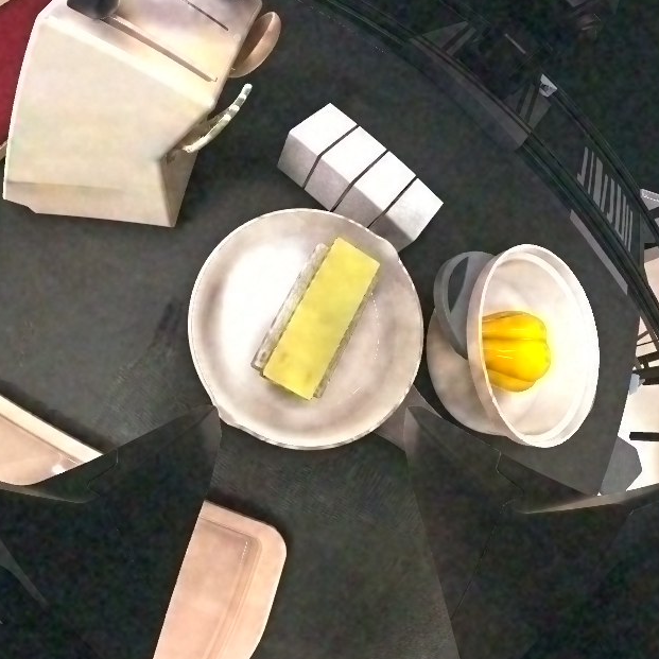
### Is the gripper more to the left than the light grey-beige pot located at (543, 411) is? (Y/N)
Y

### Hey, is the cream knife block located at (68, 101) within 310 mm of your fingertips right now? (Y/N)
Y

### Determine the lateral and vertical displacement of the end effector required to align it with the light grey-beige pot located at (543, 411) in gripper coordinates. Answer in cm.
The alignment correction needed for the light grey-beige pot located at (543, 411) in the gripper's own frame is 14.9 cm right and 5.8 cm down.

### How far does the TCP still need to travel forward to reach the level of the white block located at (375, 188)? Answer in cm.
Roughly 10.9 cm.

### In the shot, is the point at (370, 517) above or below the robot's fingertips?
The point at (370, 517) appears below the robot's fingertips in the shot.

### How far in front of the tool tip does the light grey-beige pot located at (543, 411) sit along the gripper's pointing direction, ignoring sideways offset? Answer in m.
The light grey-beige pot located at (543, 411) is 0.098 m ahead.

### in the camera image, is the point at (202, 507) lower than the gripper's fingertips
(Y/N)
Y.

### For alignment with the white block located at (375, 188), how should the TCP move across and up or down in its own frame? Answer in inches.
Aligning the claw with the white block located at (375, 188) in gripper coordinates takes 1.2 in right and 2.9 in up.

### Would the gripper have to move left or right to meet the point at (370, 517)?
Looks like right.

